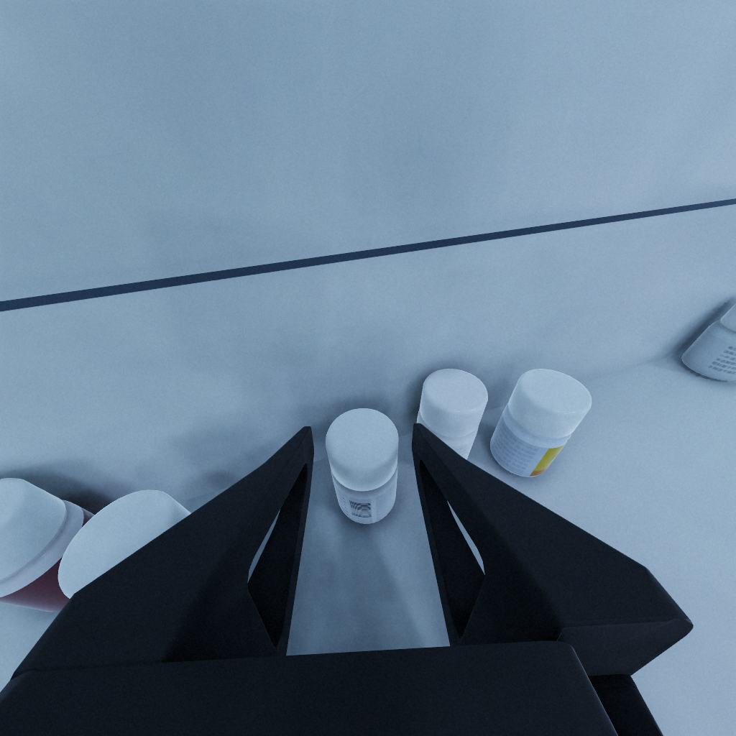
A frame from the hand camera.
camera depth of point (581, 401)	11.3 cm
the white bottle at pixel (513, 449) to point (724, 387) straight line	18.8 cm
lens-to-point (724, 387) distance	18.8 cm
